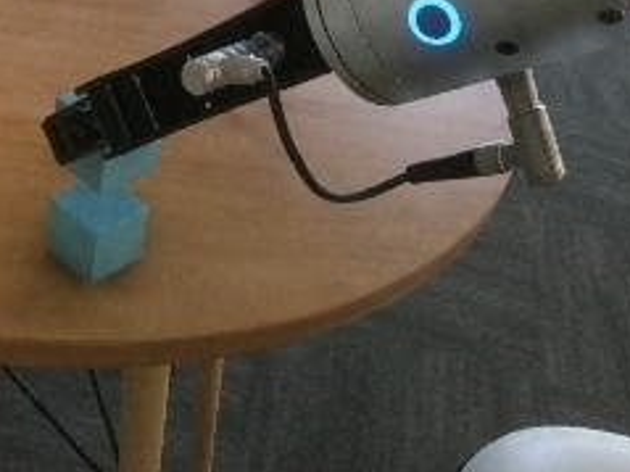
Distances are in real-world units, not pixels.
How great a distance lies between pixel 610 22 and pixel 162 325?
0.230 meters

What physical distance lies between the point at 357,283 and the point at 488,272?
1331 millimetres

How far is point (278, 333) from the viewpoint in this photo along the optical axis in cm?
38.1

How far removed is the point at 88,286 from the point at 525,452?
77.4cm

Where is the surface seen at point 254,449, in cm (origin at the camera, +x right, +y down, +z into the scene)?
(-9.1, 31.2, 125.3)

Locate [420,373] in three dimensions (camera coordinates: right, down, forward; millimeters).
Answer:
(172, 229, 1453)

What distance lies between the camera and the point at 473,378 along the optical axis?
147.5 cm

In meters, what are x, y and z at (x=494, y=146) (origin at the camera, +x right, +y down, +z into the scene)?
(0.047, -0.024, 0.231)

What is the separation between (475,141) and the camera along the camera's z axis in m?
0.535

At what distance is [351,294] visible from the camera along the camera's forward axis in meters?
0.403

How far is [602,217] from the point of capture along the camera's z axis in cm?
194.8

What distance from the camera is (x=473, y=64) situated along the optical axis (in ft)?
0.681

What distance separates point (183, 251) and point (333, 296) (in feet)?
0.238

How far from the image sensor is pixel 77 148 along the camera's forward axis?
29.3 cm

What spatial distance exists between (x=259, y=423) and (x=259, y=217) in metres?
0.912

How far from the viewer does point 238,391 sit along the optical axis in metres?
1.325

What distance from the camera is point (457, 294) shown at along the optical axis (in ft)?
5.349
